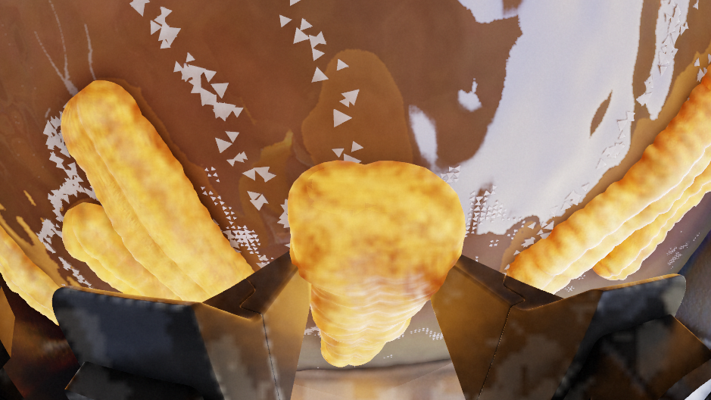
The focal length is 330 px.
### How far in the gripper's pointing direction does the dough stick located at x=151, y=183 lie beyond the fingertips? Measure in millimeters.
8 mm

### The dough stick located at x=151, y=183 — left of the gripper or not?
yes

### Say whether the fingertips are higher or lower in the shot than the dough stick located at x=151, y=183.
lower

